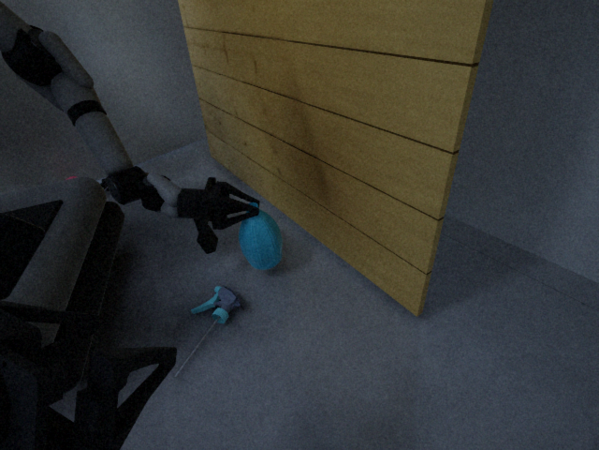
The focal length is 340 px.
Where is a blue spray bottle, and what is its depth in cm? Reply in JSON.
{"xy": [258, 237], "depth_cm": 65.8}
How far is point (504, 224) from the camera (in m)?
0.717
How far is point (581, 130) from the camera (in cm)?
53.6
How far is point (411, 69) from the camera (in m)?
0.424
